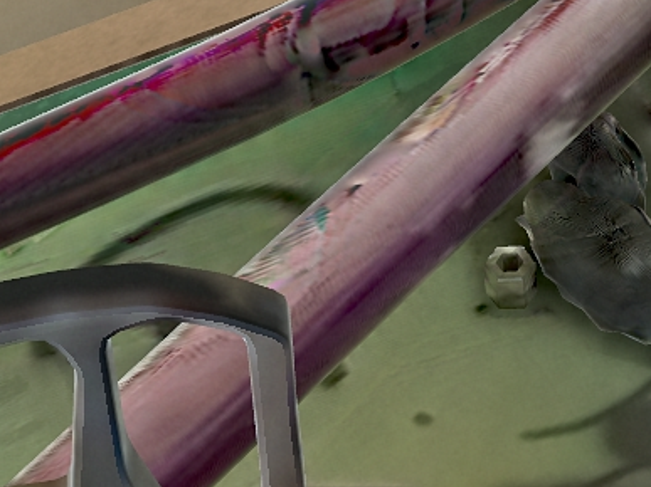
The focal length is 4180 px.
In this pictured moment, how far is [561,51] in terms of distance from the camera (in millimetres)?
1398

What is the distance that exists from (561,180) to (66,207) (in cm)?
18.6

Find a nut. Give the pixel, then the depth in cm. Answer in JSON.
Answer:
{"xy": [512, 266], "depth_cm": 142.4}

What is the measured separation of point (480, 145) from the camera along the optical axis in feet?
4.446

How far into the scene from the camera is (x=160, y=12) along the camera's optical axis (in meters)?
1.539

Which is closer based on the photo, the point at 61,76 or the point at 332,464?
the point at 332,464

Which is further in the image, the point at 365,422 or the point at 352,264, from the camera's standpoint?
the point at 365,422

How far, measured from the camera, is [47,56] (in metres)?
1.527

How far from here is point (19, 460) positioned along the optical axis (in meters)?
1.391

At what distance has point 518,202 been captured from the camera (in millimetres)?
1457

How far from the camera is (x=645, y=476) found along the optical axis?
1.365m

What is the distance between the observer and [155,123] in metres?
1.374

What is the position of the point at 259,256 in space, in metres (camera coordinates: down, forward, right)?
(0.004, 1.300, -0.020)

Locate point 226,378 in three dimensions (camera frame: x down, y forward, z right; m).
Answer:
(0.040, 1.248, -0.030)

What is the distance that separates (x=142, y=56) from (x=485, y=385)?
209 millimetres

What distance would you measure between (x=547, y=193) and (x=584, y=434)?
3.83 inches

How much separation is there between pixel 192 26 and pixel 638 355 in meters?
0.233

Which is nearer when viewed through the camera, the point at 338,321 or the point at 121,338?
the point at 338,321
